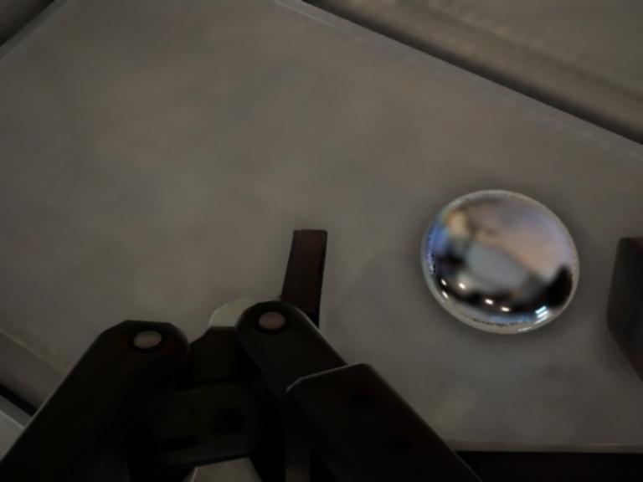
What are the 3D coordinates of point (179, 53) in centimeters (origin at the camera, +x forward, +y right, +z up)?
(22.6, -4.2, 5.5)

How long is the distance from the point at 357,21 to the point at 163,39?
6.2 cm

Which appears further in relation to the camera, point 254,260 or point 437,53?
point 437,53

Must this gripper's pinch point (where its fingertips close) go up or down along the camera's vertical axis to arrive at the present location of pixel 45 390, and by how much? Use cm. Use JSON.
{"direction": "down", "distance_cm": 2.9}

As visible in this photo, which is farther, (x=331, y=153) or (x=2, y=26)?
(x=2, y=26)

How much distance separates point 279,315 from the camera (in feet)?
0.394

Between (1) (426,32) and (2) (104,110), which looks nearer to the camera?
(2) (104,110)

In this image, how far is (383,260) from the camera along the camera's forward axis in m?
0.188

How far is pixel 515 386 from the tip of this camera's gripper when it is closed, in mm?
29

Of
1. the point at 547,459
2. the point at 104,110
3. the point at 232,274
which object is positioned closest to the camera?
the point at 547,459

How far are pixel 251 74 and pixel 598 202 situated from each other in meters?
0.102

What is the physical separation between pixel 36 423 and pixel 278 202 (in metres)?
0.109

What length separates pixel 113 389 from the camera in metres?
0.103

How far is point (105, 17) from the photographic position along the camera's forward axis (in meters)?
0.234

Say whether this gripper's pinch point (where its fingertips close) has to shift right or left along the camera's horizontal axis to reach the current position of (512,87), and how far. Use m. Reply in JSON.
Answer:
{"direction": "right", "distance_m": 0.025}

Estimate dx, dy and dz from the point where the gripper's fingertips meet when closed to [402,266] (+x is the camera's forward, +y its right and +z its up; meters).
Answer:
(0.017, -0.012, -0.001)

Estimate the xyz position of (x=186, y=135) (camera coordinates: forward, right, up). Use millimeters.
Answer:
(209, -37, 29)

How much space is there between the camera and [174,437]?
0.378ft

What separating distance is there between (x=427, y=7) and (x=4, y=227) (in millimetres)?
139

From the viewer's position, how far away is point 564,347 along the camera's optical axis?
0.573 feet

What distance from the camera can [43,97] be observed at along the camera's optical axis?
218 millimetres

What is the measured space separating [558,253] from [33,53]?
161 mm

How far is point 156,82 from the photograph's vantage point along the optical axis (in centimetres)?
22.0

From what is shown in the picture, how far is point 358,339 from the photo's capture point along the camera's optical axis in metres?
0.177

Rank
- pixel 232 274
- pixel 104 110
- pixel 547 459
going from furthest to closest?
1. pixel 104 110
2. pixel 232 274
3. pixel 547 459

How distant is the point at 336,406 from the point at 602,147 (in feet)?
0.463

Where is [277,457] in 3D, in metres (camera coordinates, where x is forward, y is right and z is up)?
(0.124, -0.007, -0.035)
